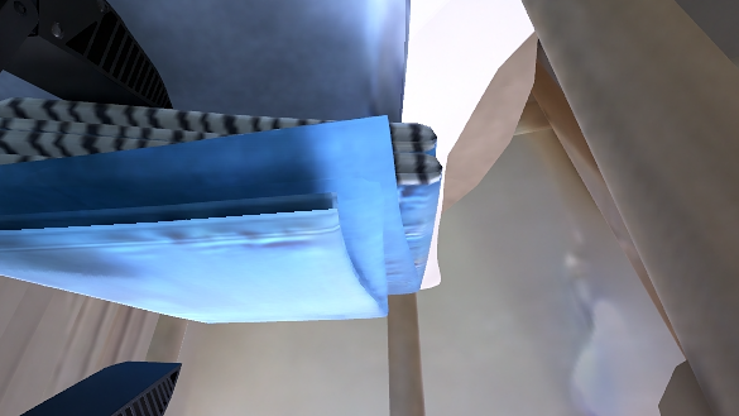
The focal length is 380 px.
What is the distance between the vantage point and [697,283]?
0.230ft

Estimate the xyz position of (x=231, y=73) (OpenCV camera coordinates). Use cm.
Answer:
(-5.7, -5.4, 15.2)

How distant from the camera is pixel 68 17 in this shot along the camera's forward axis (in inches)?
3.80

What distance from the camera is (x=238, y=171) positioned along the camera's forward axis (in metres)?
0.11

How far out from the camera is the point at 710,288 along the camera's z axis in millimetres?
68

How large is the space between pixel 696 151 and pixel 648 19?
0.04m

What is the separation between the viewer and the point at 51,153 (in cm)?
11.9

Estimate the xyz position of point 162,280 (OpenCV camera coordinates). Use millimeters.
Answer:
(-87, 30, 151)

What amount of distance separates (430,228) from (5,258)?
16.0 centimetres

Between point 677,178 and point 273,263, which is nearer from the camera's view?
point 677,178

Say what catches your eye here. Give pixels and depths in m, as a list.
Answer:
- blue jeans (102, 229): 0.096 m

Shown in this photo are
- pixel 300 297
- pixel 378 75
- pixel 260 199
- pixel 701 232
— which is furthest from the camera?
pixel 300 297

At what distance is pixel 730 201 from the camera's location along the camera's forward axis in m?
0.07

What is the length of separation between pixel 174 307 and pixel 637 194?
0.24 meters

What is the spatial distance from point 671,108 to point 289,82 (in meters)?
0.12

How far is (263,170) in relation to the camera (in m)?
0.11

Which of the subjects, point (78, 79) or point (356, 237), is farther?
point (356, 237)

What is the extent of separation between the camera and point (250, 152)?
99 millimetres
